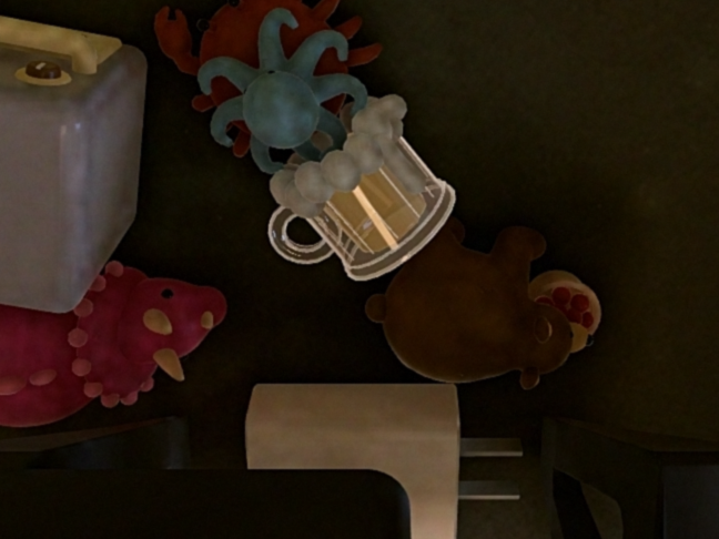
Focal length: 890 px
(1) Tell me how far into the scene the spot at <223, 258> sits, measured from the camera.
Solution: 18.4 cm
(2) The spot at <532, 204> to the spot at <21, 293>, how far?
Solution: 9.5 cm
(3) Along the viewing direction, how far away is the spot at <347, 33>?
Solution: 15.4 cm
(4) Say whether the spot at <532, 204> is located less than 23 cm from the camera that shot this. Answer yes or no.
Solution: yes
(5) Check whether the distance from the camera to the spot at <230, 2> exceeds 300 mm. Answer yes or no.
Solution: no
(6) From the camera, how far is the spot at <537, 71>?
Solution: 16.3 cm
